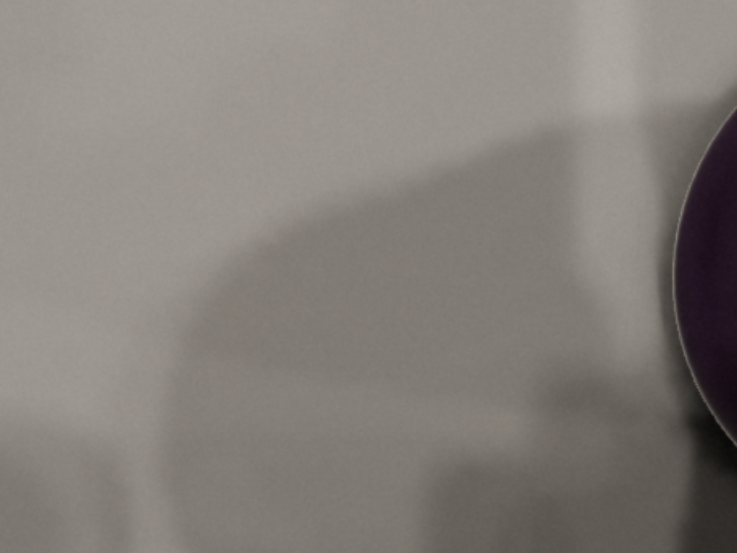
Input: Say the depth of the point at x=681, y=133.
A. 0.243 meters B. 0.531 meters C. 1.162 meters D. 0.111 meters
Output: D
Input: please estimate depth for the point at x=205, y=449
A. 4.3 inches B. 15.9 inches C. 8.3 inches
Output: A
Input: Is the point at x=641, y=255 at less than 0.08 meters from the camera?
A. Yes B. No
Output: B
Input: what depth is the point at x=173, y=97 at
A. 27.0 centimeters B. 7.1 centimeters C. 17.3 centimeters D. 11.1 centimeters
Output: D
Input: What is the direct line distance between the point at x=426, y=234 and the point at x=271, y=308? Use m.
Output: 0.017 meters
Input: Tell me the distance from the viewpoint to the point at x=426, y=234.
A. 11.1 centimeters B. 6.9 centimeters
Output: A
